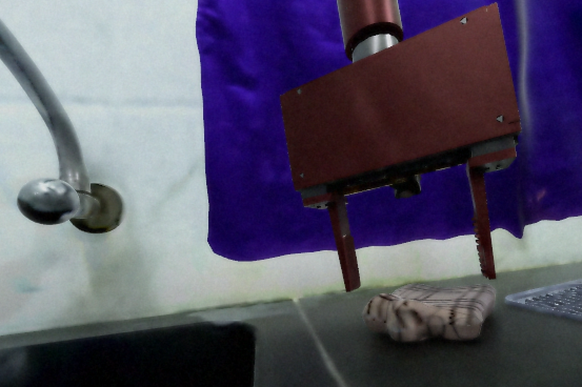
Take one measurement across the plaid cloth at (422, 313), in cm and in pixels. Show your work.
Physical size ≈ 12.7 cm
Edges: (362, 313), (491, 313)
Apparent size = 491 - 362 = 129 px
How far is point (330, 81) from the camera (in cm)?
22.0
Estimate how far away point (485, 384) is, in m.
0.171
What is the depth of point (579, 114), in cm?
58.9
